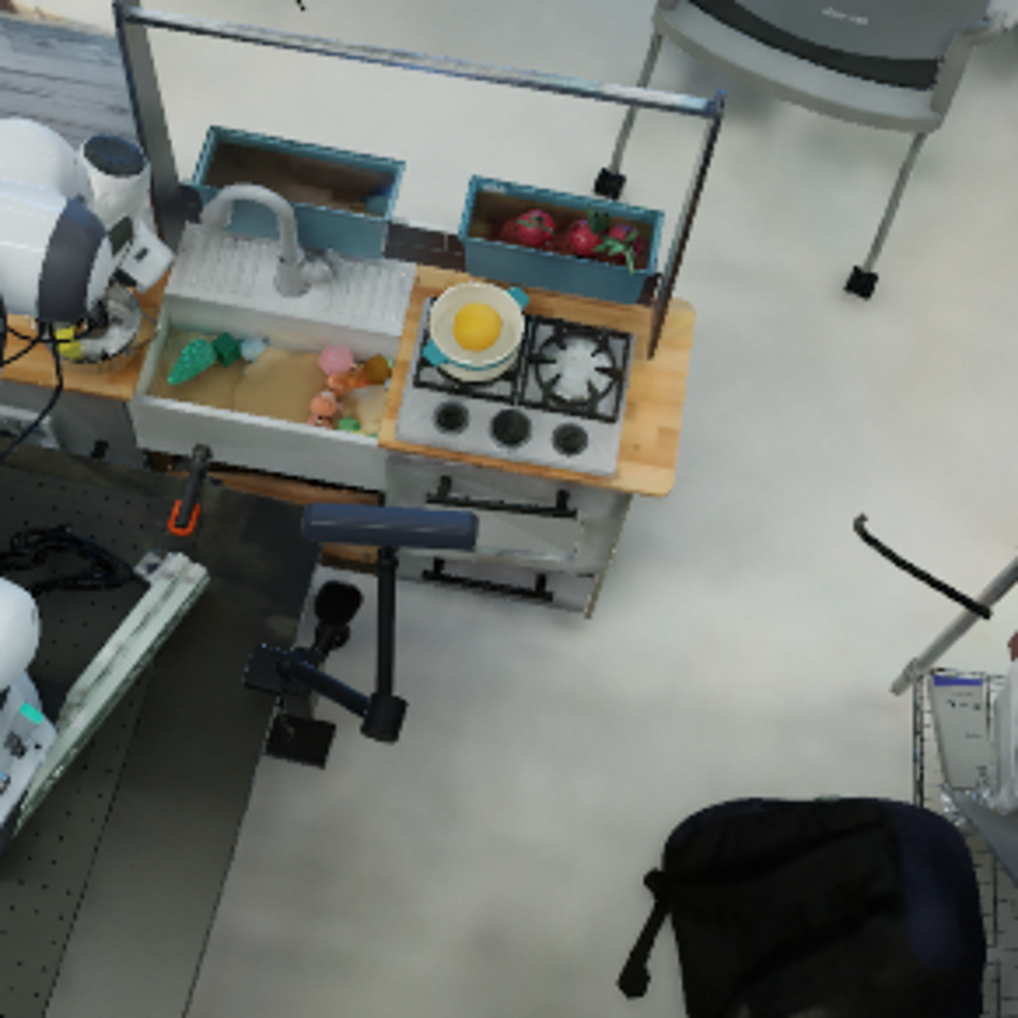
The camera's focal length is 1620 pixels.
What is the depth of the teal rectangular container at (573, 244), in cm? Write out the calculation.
Real span ≈ 26.0 cm
Endpoints: (462, 223), (657, 260)
Span in pixels = sqrt((657 - 462)^2 + (260 - 223)^2) = 198 px
Depth = focal length * real span / span in pixels = 1620 * 26.0 / 198 = 212.7 cm
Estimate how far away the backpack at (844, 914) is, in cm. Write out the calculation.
Real span ≈ 50.0 cm
Endpoints: (650, 914), (983, 914)
Span in pixels = 983 - 650 = 333 px
Depth = focal length * real span / span in pixels = 1620 * 50.0 / 333 = 243.2 cm
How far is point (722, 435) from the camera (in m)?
2.83
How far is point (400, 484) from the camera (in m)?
2.21
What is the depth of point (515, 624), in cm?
262.7
